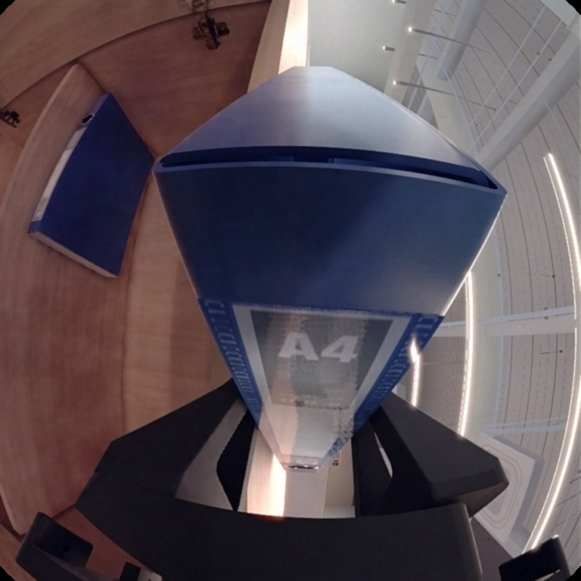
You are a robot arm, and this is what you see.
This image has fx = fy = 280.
Input: I need to center on the spot at pixel x=263, y=75. Shift left or right?
Output: left
Input: How far away along the pointing direction is the spot at pixel x=263, y=75 from the gripper fingertips, in inches?
Output: 6 inches
